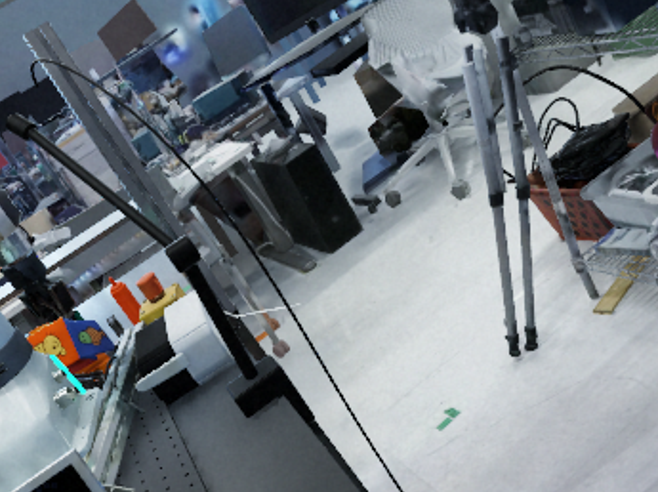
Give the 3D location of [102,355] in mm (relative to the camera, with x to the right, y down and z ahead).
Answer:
(-391, 189, 1297)

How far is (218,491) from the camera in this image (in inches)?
32.53

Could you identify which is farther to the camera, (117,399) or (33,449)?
(117,399)

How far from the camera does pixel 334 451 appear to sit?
68.34 inches

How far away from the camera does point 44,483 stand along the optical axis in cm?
56.9

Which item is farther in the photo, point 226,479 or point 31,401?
point 31,401

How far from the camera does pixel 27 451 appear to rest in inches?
34.61

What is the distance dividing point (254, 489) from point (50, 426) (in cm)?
27.4

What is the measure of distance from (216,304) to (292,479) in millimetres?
227

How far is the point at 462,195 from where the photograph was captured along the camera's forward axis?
3032 millimetres

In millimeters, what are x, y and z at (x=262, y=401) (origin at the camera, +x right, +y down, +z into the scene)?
(-82, 189, 920)

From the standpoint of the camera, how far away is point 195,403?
3.369ft

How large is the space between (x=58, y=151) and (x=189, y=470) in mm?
434

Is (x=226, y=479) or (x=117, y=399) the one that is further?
(x=117, y=399)

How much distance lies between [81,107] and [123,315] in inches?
24.78

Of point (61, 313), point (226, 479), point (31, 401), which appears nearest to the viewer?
point (226, 479)

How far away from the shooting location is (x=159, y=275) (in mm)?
1721

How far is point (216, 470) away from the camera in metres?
0.863

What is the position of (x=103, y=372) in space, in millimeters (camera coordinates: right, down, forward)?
(-370, 208, 1235)

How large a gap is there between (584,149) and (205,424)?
60.04 inches

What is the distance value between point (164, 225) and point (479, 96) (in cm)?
86.9

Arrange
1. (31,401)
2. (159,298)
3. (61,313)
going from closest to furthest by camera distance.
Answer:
(31,401)
(159,298)
(61,313)

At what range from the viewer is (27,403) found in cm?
90.3
